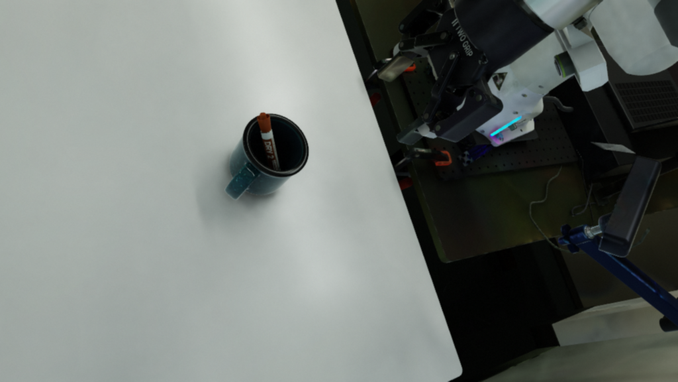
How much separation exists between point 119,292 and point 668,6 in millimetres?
666

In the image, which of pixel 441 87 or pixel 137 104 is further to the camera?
pixel 137 104

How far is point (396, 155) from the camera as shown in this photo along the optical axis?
123.6 cm

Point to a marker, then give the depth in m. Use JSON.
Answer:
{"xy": [265, 139], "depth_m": 0.742}

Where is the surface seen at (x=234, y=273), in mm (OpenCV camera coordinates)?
(-153, 121, 729)

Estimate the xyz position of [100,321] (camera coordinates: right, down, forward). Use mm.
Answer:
(-301, 165, 625)

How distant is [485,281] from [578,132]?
1.028 m

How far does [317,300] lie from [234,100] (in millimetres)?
360

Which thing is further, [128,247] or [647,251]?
[647,251]

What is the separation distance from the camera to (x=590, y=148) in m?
1.195

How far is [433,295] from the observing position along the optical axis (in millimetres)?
885

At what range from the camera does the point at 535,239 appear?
1040 millimetres

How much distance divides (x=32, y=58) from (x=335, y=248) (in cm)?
52.9

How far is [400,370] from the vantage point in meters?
0.799

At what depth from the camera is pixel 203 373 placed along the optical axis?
25.95 inches

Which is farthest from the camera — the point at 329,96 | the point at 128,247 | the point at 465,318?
the point at 465,318

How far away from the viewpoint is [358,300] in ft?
2.657

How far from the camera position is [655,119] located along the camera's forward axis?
1274mm
